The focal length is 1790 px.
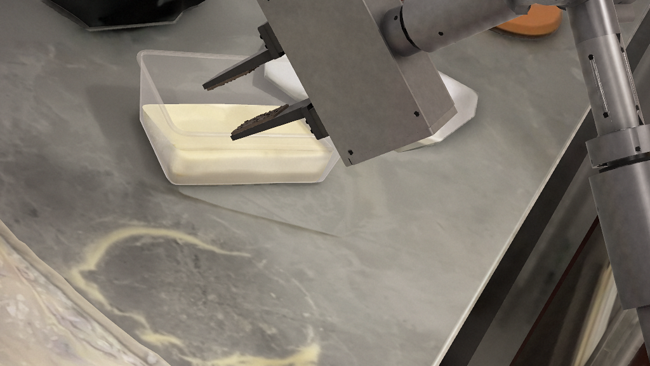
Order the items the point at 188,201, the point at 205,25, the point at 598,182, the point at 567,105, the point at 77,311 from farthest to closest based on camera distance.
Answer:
the point at 567,105, the point at 205,25, the point at 188,201, the point at 77,311, the point at 598,182

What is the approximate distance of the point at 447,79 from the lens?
1762 millimetres

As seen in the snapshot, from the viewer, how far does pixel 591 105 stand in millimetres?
1214

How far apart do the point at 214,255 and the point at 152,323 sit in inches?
4.36

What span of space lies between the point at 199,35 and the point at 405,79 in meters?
0.456

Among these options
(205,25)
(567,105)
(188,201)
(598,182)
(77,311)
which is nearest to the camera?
(598,182)

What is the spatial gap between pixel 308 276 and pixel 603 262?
2.668 ft

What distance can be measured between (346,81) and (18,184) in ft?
0.975

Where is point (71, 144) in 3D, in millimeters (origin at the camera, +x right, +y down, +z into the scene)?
(-210, -32, 1484)

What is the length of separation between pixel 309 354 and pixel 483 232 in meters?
0.279

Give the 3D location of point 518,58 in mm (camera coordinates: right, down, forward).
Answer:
(203, -131, 1875)

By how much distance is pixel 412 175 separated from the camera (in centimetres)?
163.2

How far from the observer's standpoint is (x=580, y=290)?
2284 mm

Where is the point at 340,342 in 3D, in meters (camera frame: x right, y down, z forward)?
(0.012, 0.125, 1.412)

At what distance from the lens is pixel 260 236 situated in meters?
1.480

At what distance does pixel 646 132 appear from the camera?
46.94 inches

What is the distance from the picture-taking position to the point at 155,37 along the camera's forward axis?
1655 mm

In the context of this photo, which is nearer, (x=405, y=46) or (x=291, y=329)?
(x=405, y=46)

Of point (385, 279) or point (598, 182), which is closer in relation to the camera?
point (598, 182)

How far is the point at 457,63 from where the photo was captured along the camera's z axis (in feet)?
5.972

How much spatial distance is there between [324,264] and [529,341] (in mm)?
1205

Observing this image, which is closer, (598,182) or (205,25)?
(598,182)

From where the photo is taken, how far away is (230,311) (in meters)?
1.393
